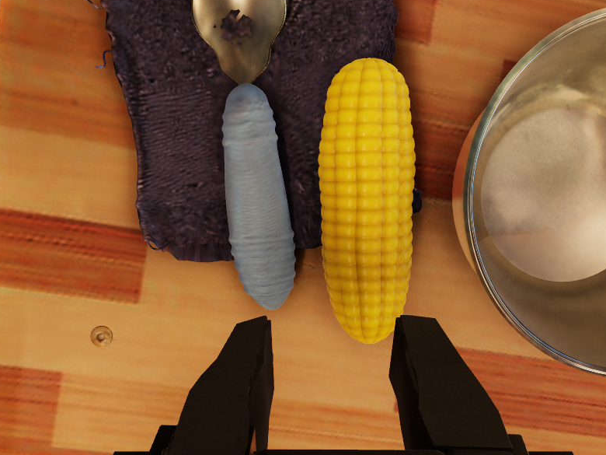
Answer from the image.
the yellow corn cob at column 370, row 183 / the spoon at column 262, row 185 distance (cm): 4.0
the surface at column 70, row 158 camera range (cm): 19.4
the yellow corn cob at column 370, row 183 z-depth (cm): 15.7
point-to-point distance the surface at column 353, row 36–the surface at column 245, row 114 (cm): 5.0
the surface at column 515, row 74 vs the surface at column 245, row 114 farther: surface at column 245, row 114
